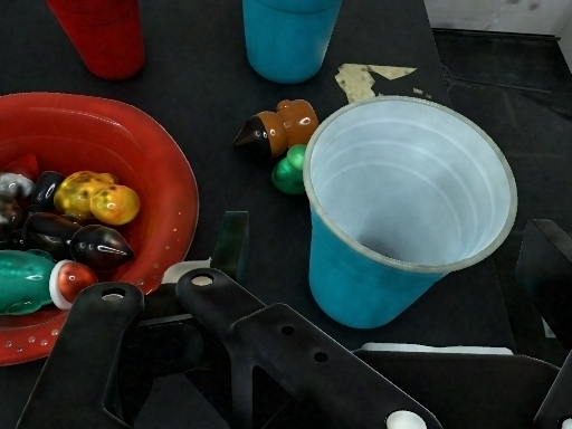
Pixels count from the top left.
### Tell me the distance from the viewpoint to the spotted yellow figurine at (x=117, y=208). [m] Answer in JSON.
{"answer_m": 0.297}

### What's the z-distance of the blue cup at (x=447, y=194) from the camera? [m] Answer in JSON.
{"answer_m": 0.274}

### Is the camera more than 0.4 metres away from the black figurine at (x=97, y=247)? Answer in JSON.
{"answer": false}

